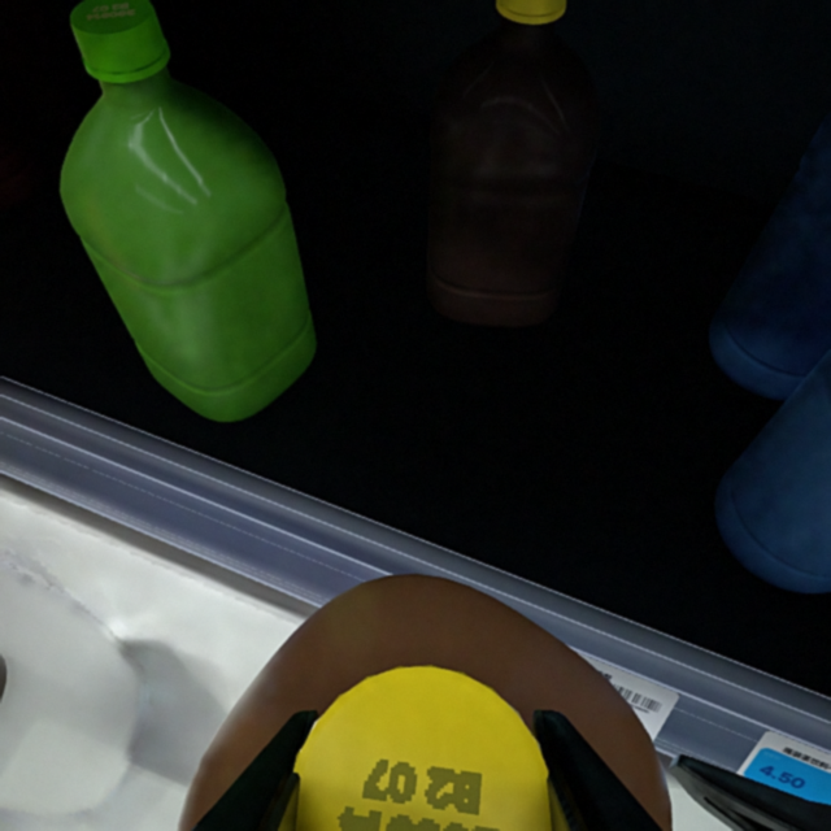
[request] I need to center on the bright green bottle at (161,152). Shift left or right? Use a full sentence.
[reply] Measured against the claw, the bright green bottle at (161,152) lies left.
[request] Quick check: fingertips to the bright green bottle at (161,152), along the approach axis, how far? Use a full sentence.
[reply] Along the gripper's pointing direction, the bright green bottle at (161,152) lies ahead of the fingertips by 22 centimeters.
